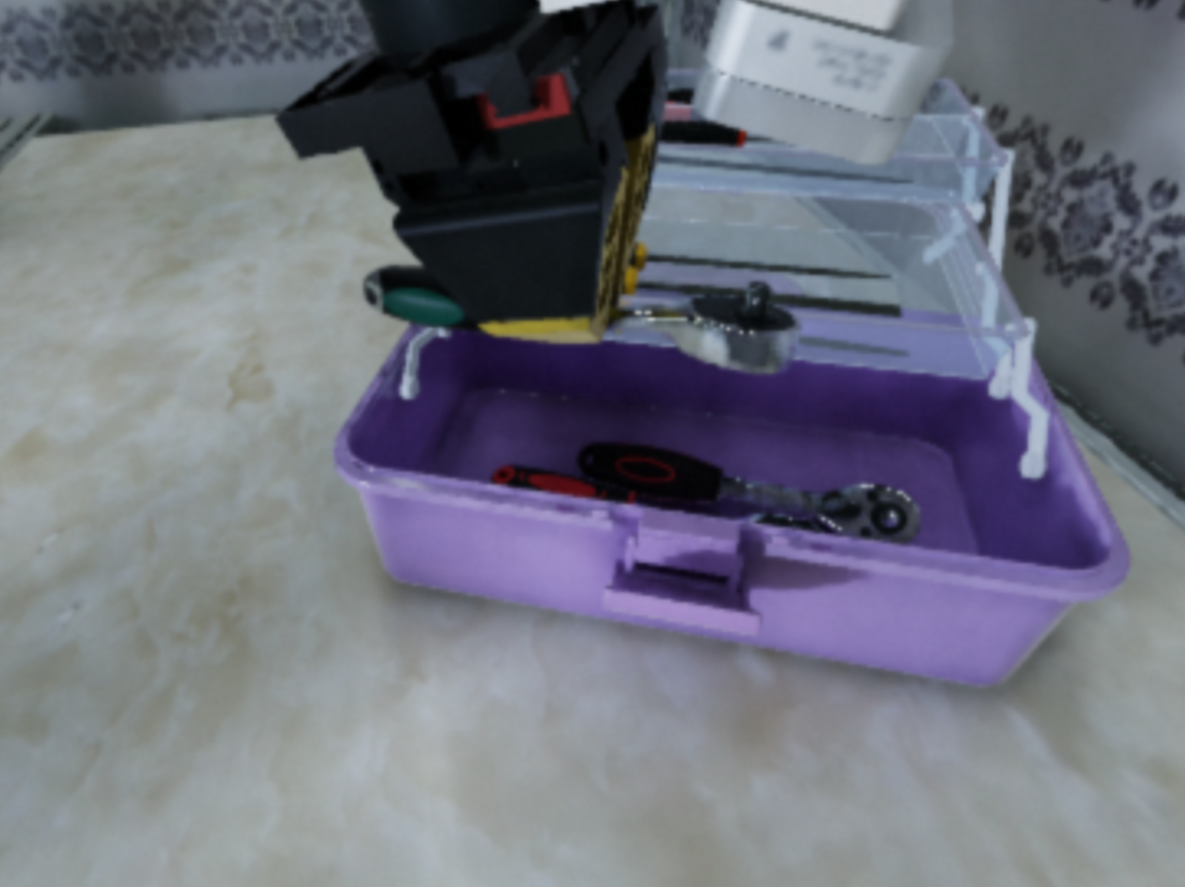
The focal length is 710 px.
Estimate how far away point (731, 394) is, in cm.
37.0
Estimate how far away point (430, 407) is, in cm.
35.4
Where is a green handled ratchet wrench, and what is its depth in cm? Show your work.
Position in the image: (754, 325)
Endpoints: (605, 327), (801, 327)
Apparent span = 801 - 605 = 196 px
Real span ≈ 5.8 cm
Depth = focal length * real span / apparent span = 710 * 5.8 / 196 = 21.0 cm
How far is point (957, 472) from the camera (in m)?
0.340
